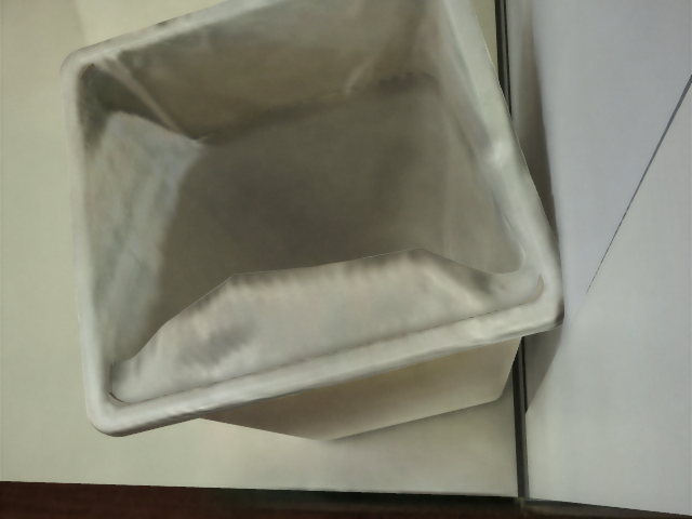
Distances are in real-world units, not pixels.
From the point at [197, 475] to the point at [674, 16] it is 117 cm.
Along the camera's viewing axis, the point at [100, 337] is 60 cm out.
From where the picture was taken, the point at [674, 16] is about 21 cm away.
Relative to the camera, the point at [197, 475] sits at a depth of 123 cm.
